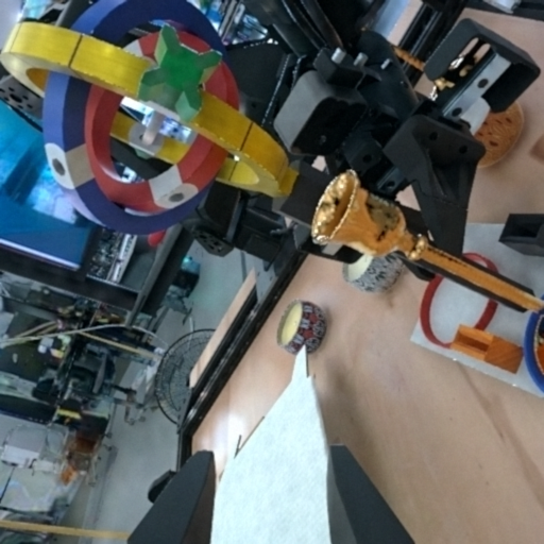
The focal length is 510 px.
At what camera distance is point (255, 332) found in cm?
75.2

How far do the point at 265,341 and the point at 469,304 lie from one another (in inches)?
15.95

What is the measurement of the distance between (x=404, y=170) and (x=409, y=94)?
7.3cm

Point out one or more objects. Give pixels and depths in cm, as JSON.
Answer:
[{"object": "gold candle holder", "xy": [385, 227], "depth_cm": 20.3}, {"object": "patterned candle", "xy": [306, 326], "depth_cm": 54.6}]

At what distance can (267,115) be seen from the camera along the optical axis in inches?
15.91

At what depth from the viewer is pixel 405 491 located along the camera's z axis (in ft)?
1.193

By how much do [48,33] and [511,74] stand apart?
0.247 m

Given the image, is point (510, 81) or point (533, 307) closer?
point (533, 307)

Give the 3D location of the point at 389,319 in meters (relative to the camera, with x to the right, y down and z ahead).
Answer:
(0.106, 0.043, 0.463)

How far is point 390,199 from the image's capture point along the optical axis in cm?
34.0

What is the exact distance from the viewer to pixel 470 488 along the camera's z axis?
315 millimetres

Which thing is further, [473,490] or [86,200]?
[473,490]

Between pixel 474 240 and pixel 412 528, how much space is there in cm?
20.3

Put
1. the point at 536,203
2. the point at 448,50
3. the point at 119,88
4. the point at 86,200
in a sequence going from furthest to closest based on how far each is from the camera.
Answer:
1. the point at 536,203
2. the point at 448,50
3. the point at 86,200
4. the point at 119,88

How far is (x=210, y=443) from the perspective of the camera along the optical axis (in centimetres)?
76.3

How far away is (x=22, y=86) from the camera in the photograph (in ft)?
1.478

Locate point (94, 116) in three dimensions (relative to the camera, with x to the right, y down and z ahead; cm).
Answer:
(-8.4, -7.3, 24.2)

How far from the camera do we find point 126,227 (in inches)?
9.21
